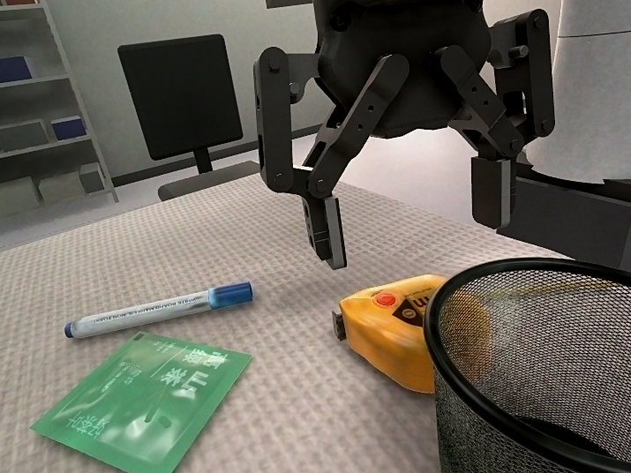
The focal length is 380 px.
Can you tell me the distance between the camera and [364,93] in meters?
0.16

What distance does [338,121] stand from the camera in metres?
0.19

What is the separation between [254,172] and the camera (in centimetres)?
146.0

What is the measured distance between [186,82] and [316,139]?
1.43 m

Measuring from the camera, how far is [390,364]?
0.21m

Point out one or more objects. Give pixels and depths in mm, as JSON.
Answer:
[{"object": "green packet", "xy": [138, 409], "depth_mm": 211}, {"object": "black mesh pen holder", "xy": [552, 460], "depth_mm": 85}]

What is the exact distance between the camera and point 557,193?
1.397 ft

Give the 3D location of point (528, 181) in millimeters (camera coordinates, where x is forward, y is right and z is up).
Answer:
(454, 251, 67)

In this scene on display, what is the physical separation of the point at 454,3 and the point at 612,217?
33.8cm

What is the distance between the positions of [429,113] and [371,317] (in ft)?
0.37

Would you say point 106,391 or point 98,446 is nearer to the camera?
point 98,446

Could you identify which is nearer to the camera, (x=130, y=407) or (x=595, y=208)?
(x=130, y=407)

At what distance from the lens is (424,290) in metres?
0.23

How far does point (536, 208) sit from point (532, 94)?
0.31 metres

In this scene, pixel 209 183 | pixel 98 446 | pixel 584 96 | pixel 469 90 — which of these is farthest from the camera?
pixel 209 183

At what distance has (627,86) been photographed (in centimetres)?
35.9

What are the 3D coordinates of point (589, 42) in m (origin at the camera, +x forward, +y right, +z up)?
(0.363, 0.262, 0.186)

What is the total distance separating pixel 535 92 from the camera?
0.18 m
